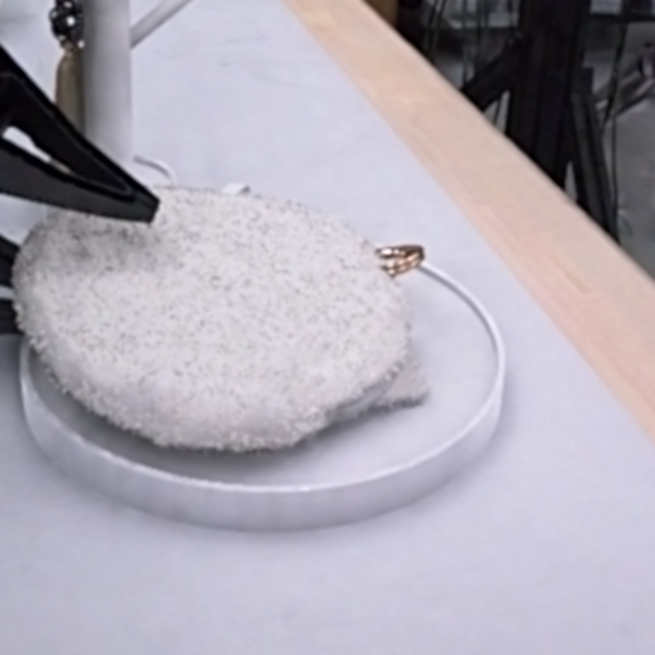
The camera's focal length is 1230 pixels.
**What's the distance from my viewpoint to the spot at x=4, y=268?**
44.9 centimeters

**I'd like to know how much farther the spot at x=114, y=154 is than the spot at x=275, y=385 from where the camera is.**
15.8 centimeters

**So how far away from us is the spot at x=231, y=396 in this picture?**
36.2 centimeters

